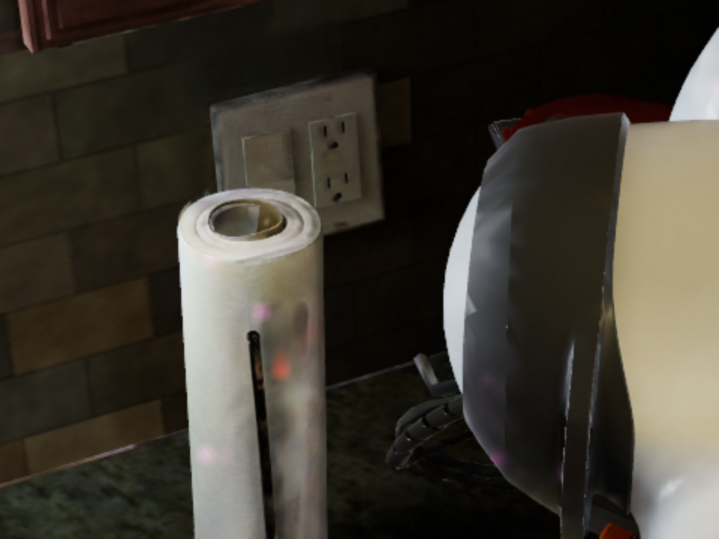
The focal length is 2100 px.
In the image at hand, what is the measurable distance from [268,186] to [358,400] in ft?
0.639

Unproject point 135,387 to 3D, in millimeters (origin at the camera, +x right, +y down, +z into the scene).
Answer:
(-156, 82, 1463)

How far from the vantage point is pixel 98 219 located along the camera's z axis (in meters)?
1.386

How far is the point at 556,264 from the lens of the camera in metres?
0.546

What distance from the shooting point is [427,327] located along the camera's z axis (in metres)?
1.553

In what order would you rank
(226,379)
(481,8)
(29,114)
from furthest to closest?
(481,8) > (29,114) > (226,379)

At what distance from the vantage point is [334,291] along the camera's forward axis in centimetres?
150.0

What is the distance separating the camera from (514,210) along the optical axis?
557 millimetres

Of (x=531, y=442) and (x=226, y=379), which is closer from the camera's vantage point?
(x=531, y=442)

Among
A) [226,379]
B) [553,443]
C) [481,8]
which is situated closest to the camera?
[553,443]

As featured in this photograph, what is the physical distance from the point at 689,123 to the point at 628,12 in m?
0.937

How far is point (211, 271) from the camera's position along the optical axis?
1.147 meters

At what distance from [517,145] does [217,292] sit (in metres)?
0.594

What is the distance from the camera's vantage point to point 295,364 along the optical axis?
46.83 inches

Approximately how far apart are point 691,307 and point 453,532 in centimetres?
87.1

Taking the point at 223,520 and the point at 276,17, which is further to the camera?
the point at 276,17

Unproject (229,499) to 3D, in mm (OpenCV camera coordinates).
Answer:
(-77, 136, 1241)

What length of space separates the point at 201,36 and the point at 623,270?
0.843 metres

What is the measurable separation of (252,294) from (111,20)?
1.006 ft

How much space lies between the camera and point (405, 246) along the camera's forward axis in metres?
1.509

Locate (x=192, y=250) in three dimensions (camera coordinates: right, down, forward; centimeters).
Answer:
(-9.1, -1.0, 115.1)

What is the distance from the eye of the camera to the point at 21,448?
1.445 metres
